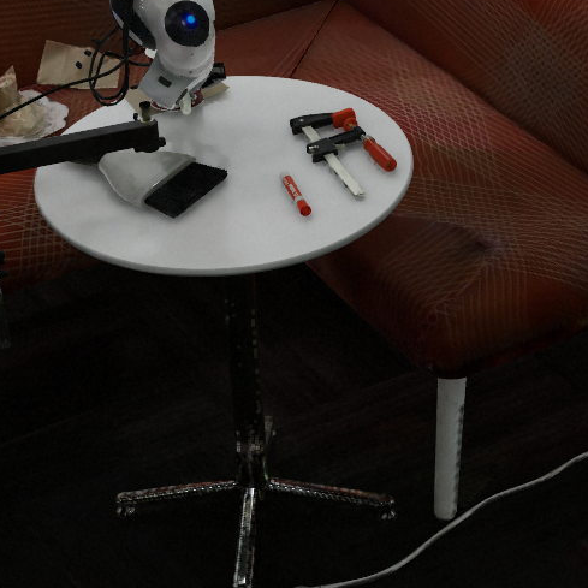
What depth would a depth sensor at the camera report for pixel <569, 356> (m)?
About 4.11m from the camera.
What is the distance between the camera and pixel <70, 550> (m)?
Somewhere near 3.69m.
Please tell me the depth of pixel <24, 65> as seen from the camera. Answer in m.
Pixel <24, 65> sits about 4.20m away.
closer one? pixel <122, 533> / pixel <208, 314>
Should be pixel <122, 533>.
